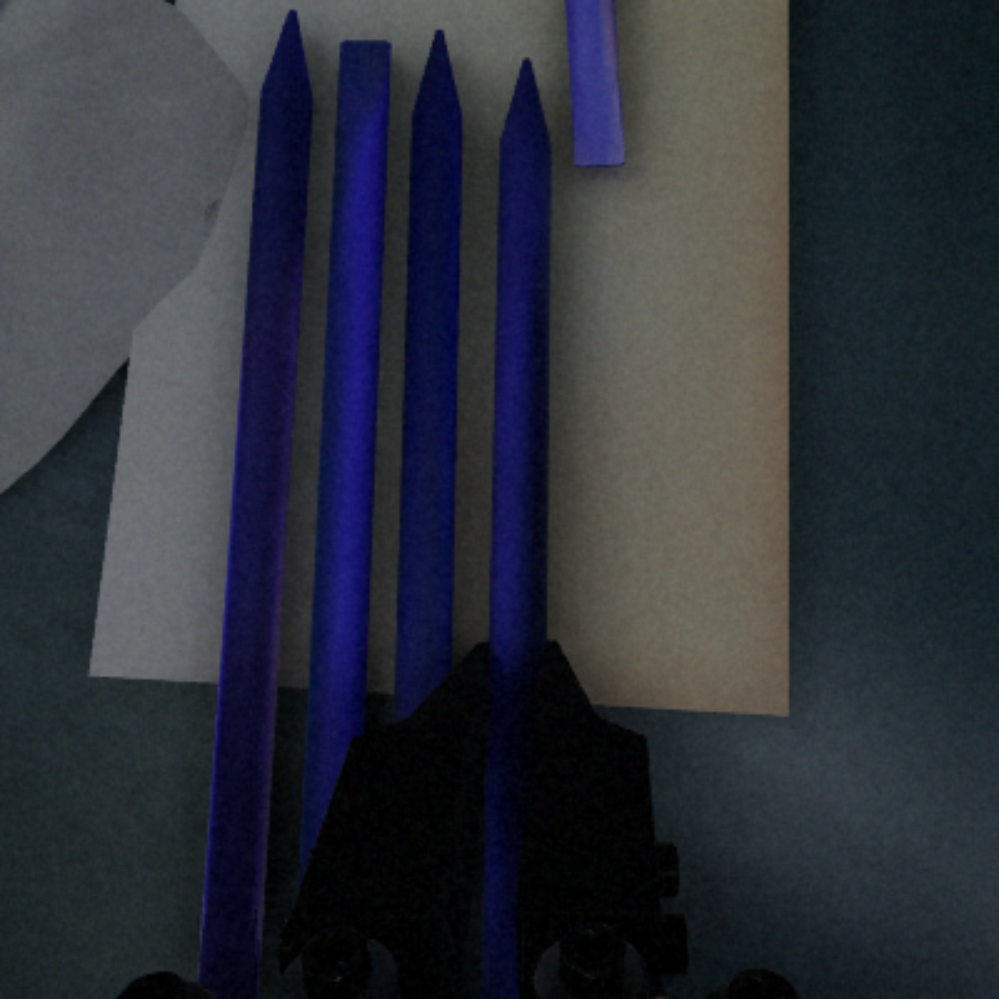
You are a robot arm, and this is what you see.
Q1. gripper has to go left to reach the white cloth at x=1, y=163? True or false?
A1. True.

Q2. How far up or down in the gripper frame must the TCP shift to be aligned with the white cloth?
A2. Moving 6.6cm up aligns it.

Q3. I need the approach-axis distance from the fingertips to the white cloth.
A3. The white cloth: 3.3cm.

